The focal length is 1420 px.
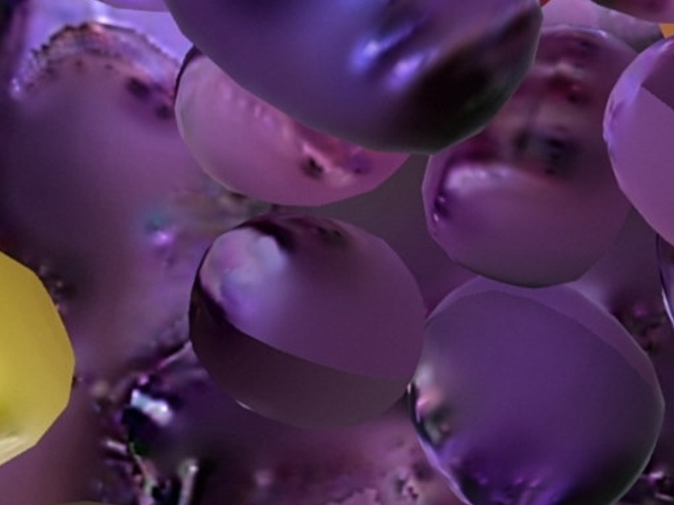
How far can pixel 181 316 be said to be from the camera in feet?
0.857

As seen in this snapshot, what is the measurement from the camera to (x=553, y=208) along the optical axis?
0.725 ft

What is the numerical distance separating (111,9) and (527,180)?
0.253 ft

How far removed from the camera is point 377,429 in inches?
10.48

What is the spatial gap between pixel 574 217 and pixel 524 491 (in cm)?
4.8

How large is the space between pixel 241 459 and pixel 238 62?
101 mm

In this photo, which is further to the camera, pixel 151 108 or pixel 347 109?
pixel 151 108

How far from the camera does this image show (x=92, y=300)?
259 millimetres

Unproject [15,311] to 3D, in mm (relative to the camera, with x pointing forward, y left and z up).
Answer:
(228, 51, -9)

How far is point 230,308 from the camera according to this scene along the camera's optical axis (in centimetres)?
22.4

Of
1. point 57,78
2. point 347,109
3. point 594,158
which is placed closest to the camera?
point 347,109

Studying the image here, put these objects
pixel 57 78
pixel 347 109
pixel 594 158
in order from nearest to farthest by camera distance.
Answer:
pixel 347 109 < pixel 594 158 < pixel 57 78

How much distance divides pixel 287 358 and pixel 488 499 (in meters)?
0.047

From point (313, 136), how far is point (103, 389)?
78 millimetres

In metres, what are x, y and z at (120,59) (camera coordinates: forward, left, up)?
(0.244, 0.037, 0.033)

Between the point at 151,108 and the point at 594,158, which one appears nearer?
the point at 594,158

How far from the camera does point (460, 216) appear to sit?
22.7cm

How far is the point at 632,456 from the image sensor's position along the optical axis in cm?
23.6

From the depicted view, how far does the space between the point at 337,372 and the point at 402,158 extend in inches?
1.39

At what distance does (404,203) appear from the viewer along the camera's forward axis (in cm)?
25.0

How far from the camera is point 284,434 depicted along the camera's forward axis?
268mm

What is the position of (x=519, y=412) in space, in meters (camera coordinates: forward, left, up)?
(0.230, -0.030, -0.026)
